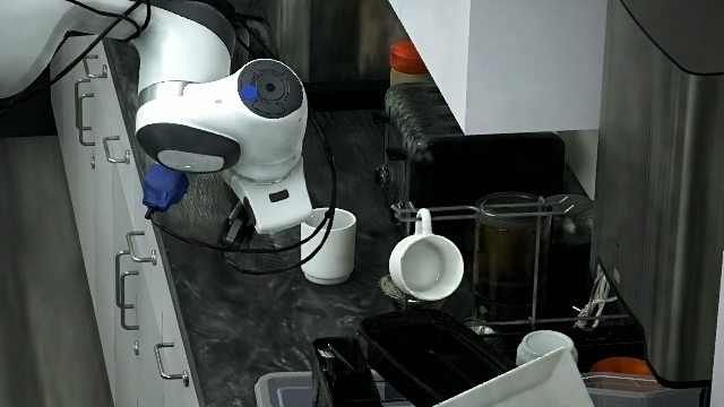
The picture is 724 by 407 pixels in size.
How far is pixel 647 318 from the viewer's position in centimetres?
292.5

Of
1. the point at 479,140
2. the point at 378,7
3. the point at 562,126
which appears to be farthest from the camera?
the point at 378,7

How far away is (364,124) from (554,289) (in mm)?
788

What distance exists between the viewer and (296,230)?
403.6 cm

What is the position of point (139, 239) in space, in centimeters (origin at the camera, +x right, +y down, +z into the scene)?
(-36.4, 5.8, 441.1)

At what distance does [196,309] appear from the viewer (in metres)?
3.783

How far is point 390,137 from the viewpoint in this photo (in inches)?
159.73

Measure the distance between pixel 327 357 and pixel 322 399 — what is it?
7.9 cm

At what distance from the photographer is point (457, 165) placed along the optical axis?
3.901m

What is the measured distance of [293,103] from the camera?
2788 millimetres

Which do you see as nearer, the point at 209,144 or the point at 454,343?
the point at 209,144

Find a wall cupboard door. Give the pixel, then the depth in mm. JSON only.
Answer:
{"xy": [444, 31], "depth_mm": 3280}

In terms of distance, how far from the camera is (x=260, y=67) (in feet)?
9.161

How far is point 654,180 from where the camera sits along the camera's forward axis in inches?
112.95

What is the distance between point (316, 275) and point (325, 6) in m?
0.725

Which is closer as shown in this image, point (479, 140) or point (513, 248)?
point (513, 248)

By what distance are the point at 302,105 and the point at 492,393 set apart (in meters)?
0.504

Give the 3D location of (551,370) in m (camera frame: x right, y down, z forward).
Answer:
(0.220, 0.194, 3.124)

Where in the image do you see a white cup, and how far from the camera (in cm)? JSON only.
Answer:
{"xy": [416, 268], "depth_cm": 329.8}
